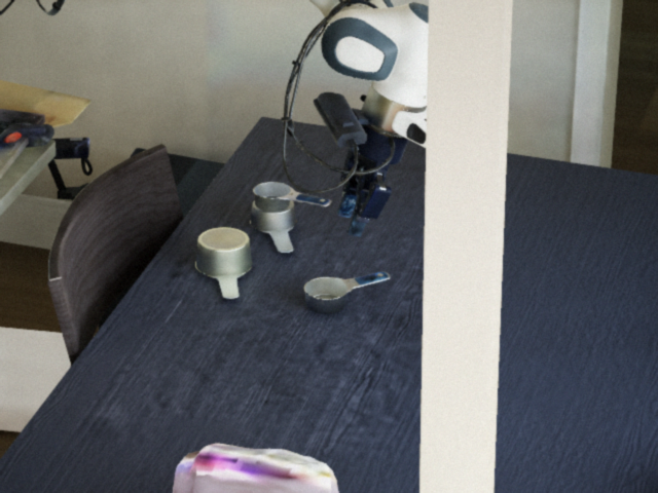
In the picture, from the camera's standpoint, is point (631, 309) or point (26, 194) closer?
point (631, 309)

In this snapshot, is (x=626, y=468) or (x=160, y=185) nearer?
(x=626, y=468)

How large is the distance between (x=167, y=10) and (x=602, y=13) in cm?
91.8

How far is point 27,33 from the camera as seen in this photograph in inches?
191.22

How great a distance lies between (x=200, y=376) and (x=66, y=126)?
1.804 metres

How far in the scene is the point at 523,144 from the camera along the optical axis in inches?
182.47

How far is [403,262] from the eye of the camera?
3526mm

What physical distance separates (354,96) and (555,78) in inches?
16.84

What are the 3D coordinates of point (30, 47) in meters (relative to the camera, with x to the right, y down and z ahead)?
(-0.637, -0.424, 4.872)

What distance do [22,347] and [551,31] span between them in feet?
4.054

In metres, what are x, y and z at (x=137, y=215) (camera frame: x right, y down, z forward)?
(-0.300, -0.049, 3.580)

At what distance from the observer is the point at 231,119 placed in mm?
4809

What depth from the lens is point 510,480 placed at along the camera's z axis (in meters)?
3.022

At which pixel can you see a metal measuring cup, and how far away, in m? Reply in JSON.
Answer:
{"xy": [259, 222], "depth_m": 3.598}

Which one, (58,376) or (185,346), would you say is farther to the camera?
(58,376)

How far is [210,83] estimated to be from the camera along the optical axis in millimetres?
4783

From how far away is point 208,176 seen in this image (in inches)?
185.99

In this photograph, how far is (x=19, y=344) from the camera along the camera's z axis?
4.624 metres
